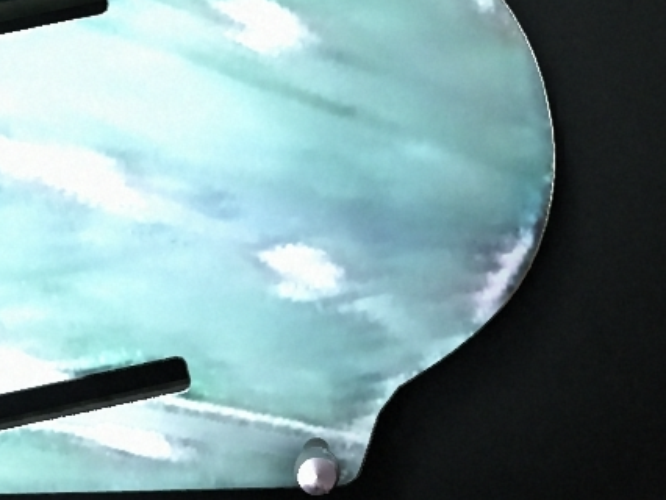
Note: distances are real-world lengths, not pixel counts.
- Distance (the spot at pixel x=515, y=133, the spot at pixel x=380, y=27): 4.8 centimeters
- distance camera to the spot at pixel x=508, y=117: 24.1 centimeters
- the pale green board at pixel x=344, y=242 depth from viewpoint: 24.1 centimeters
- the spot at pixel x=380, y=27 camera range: 23.9 centimeters
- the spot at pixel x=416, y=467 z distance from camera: 26.4 centimeters
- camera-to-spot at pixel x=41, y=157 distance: 23.8 centimeters
